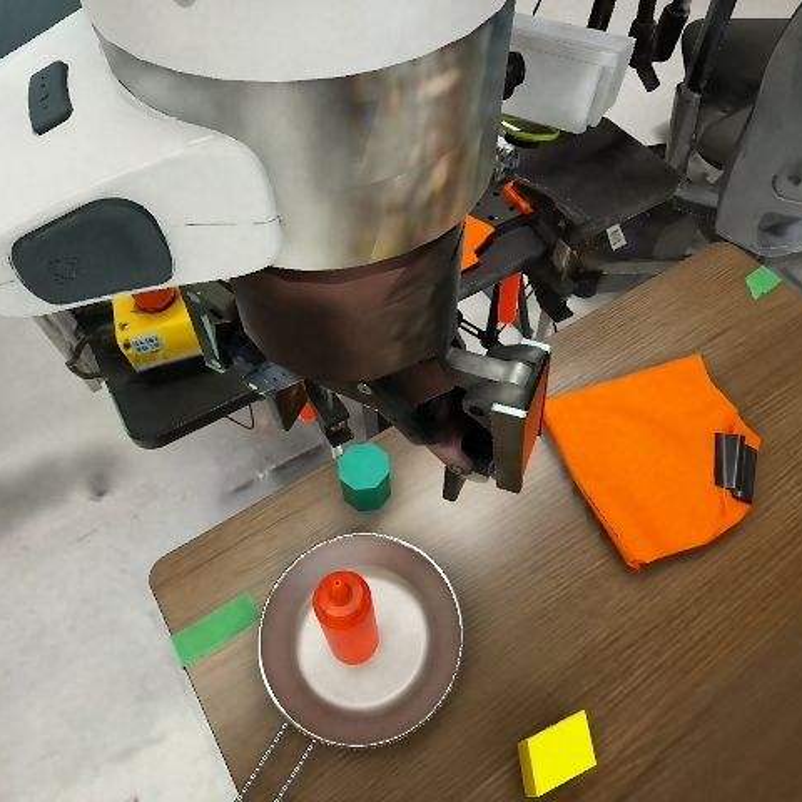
Q1. Do you know how wide the green octagonal block at pixel x=361, y=463 is?
A1. 0.037 m

